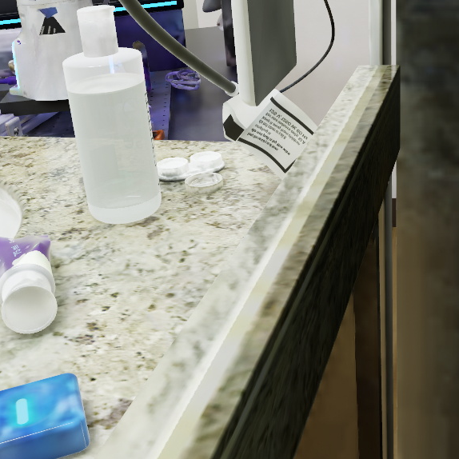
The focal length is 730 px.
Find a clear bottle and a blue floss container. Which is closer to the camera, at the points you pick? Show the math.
Clear bottle: pixel (92, 74), depth ~ 51.5 cm
Blue floss container: pixel (33, 429), depth ~ 33.0 cm
Depths: 33.0 < 51.5
Closer: blue floss container
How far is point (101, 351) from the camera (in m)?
0.411
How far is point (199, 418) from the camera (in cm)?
24.0
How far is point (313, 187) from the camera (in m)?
0.406
